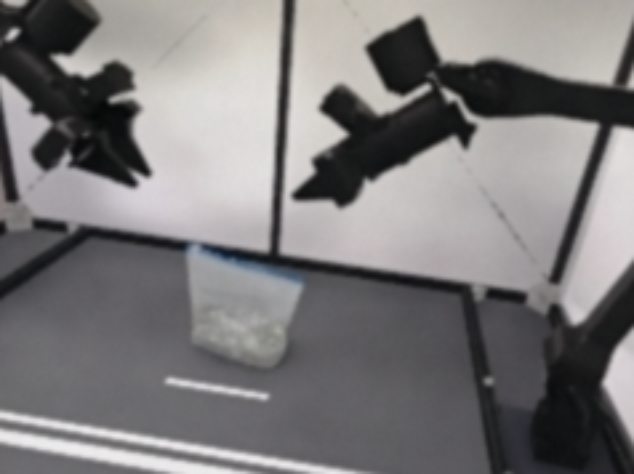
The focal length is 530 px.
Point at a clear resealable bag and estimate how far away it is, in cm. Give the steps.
Pixel: (238, 307)
Edge pixels: (192, 295), (287, 324)
Apparent span = sqrt((287 - 192)^2 + (324 - 295)^2) = 99 px
True span: about 15.9 cm
Depth = focal length * true span / apparent span = 530 * 15.9 / 99 = 85.1 cm
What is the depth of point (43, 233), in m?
1.155
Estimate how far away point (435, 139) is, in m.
0.571
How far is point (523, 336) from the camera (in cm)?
97.2
